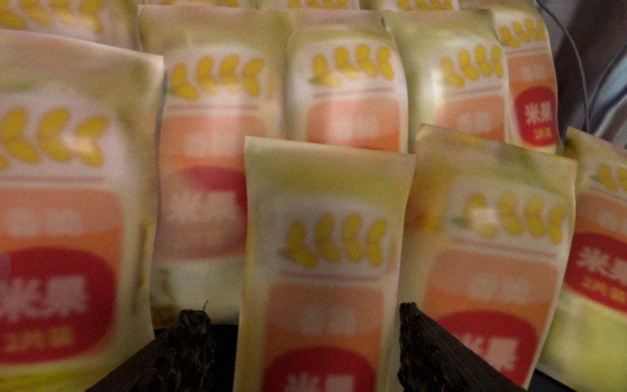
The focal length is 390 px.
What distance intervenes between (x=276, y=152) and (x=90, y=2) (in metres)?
0.063

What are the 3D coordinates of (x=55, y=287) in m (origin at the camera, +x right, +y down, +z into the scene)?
(-0.056, 0.020, 0.085)

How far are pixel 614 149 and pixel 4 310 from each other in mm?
203

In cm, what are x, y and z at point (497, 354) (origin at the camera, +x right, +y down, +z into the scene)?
(4.6, 4.0, 9.8)

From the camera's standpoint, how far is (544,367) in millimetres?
123

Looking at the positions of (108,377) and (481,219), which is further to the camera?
(481,219)

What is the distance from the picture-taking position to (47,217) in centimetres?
8.3

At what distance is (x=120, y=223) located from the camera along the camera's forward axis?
0.281ft

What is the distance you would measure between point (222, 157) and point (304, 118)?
26 mm

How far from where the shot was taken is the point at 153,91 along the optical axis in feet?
0.304

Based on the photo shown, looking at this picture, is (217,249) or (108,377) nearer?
(108,377)

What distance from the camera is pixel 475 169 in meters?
0.103

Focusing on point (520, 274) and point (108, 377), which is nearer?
point (108, 377)

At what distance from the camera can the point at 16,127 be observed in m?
0.077

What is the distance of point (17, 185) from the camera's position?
7.9 centimetres

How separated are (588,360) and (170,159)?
0.137 meters

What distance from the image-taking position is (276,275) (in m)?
0.084
